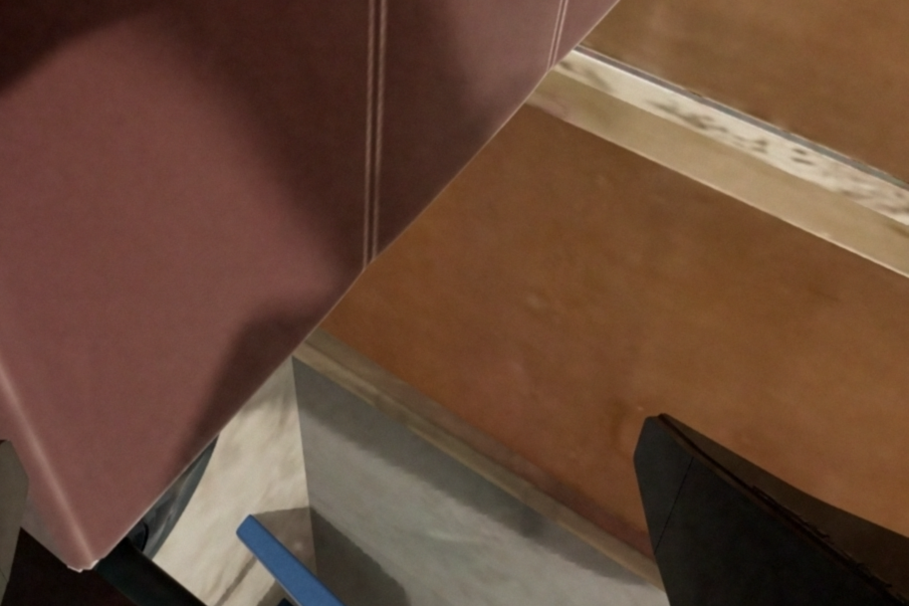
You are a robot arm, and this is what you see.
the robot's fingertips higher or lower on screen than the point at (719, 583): higher
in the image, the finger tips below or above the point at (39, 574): above
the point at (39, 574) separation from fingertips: 264 mm
